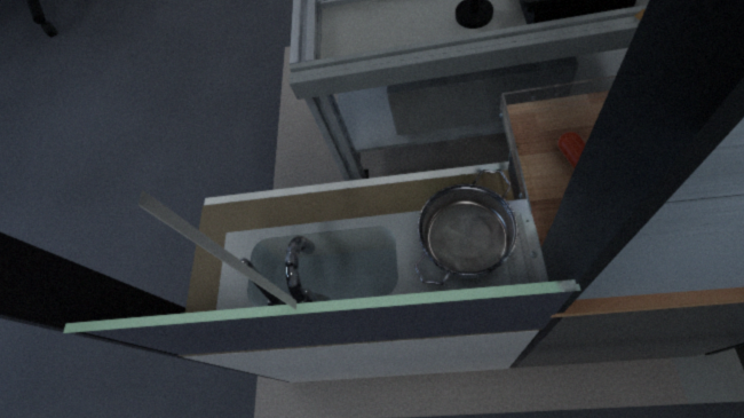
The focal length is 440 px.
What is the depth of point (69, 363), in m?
1.042
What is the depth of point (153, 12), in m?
1.654
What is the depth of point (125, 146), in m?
1.349
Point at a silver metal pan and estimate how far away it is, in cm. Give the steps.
Position in the image: (450, 225)
Opposite edges: (418, 236), (516, 216)
Size in the image = √((516 - 418)² + (236 - 216)²) = 100 px
Physical size ≈ 9.8 cm
Depth = focal length · physical size / size in the image = 440 · 9.8 / 100 = 43.1 cm
